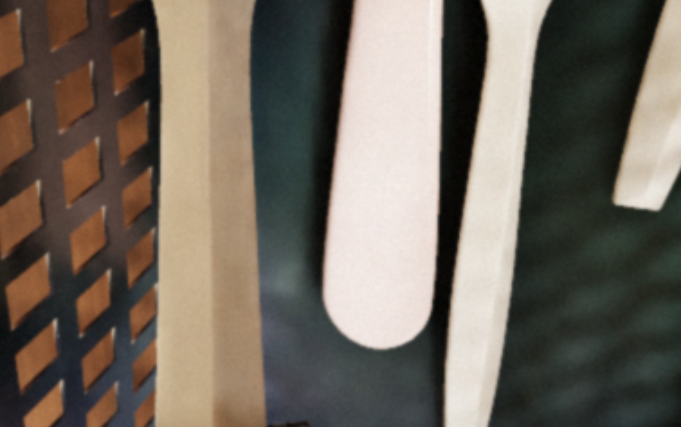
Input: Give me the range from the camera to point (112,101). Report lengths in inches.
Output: 5.3 inches
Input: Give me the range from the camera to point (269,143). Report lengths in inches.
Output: 7.1 inches
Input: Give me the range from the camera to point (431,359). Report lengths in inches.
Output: 7.7 inches
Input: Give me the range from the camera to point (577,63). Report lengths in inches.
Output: 6.2 inches
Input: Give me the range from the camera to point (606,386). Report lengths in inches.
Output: 7.4 inches
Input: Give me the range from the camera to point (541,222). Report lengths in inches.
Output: 6.8 inches
